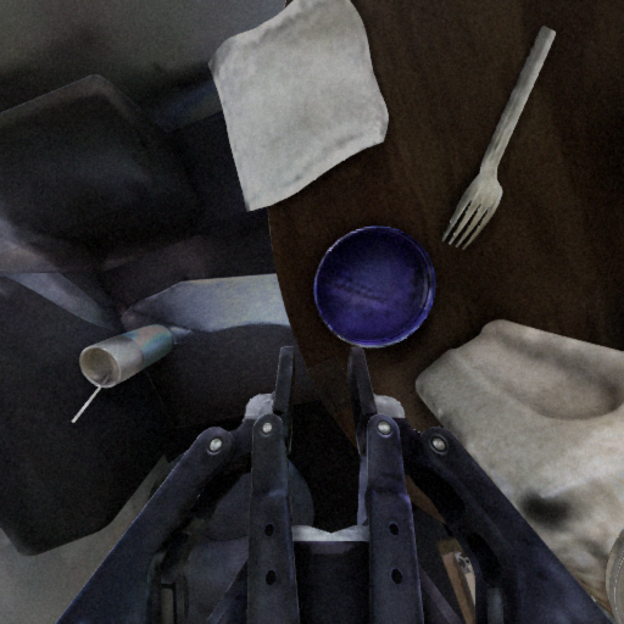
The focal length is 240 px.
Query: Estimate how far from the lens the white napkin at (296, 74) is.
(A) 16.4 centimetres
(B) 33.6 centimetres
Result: (A) 16.4 centimetres
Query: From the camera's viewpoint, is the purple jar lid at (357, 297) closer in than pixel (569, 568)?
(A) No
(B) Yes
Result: (A) No
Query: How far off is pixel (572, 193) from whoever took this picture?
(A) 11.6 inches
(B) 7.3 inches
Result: (B) 7.3 inches
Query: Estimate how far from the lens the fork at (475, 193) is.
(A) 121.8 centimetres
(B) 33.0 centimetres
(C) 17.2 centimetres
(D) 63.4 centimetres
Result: (C) 17.2 centimetres
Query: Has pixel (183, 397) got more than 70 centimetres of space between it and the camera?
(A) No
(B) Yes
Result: (B) Yes
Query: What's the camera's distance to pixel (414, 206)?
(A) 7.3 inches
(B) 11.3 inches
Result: (A) 7.3 inches
